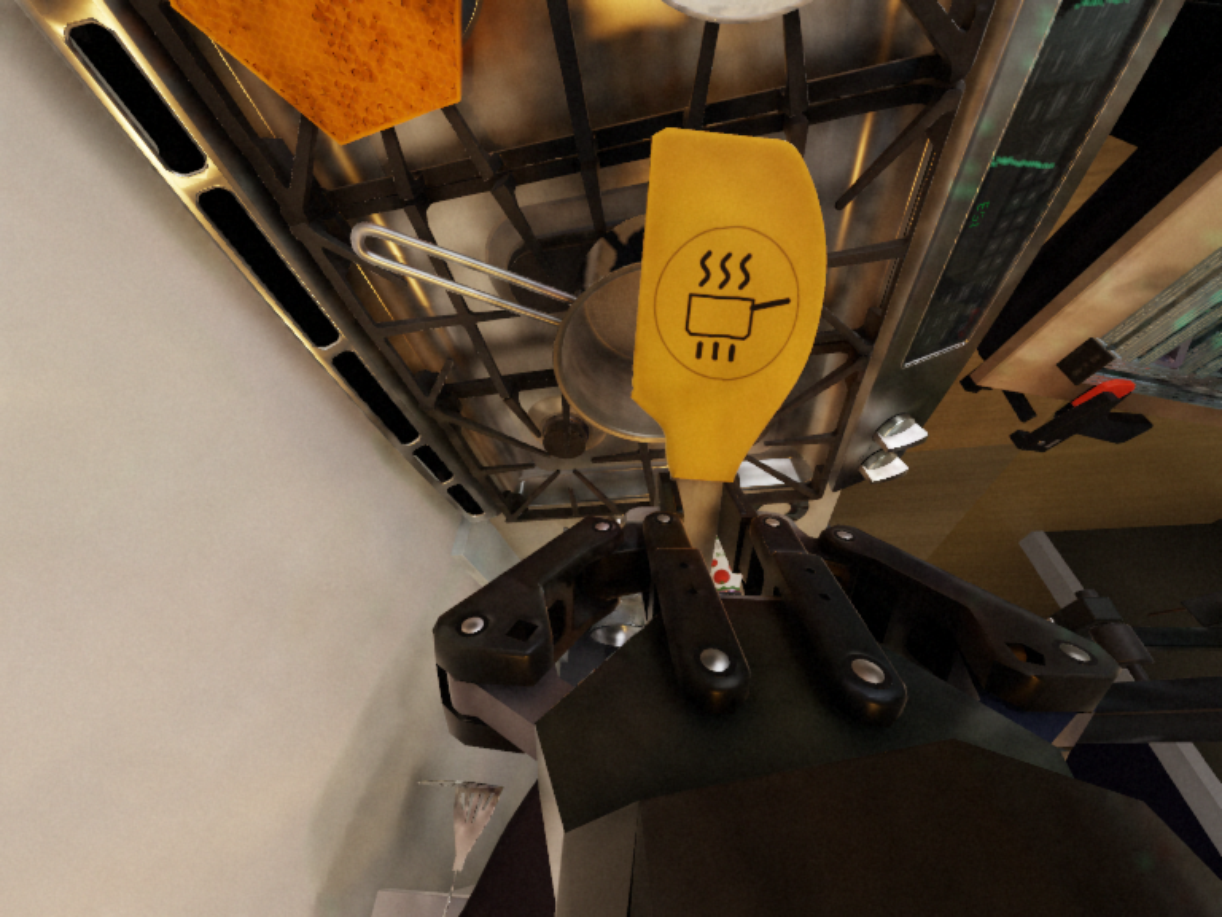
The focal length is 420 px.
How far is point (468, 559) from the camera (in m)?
0.716
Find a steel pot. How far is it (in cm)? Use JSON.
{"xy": [592, 351], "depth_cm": 41.8}
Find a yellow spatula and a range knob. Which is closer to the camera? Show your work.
Yellow spatula: pixel (735, 257), depth ≈ 13.7 cm
Range knob: pixel (904, 430), depth ≈ 54.0 cm
Compare the depths: 13.7 < 54.0
Answer: yellow spatula
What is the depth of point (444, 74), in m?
0.272
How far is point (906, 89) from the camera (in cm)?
29.5
